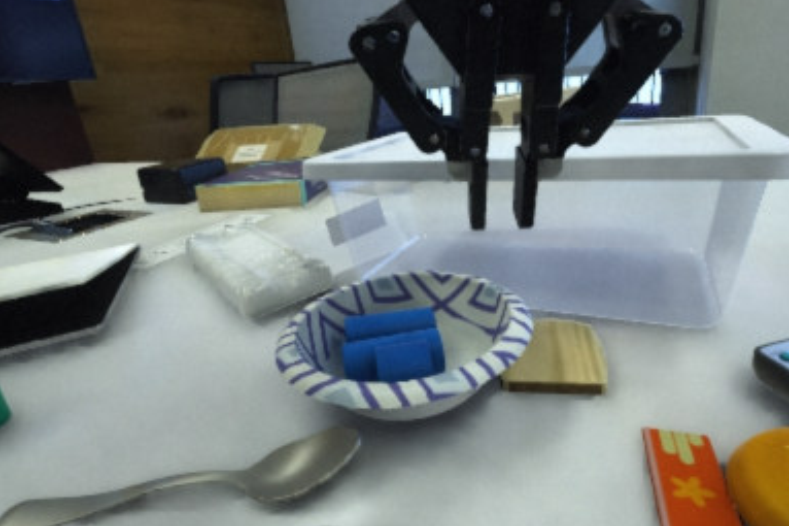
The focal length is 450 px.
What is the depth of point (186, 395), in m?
0.29
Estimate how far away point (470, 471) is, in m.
0.21
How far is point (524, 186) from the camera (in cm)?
21.6
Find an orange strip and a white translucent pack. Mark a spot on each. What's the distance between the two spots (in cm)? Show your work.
Orange strip: pixel (691, 520), depth ≈ 17.5 cm
White translucent pack: pixel (242, 273), depth ≈ 41.2 cm
Gap in the image plane ≈ 28.1 cm
Depth gap = 41.2 - 17.5 = 23.7 cm
Distance = √(gap in the image plane² + depth gap²) = √(28.1² + 23.7²) = 36.8 cm
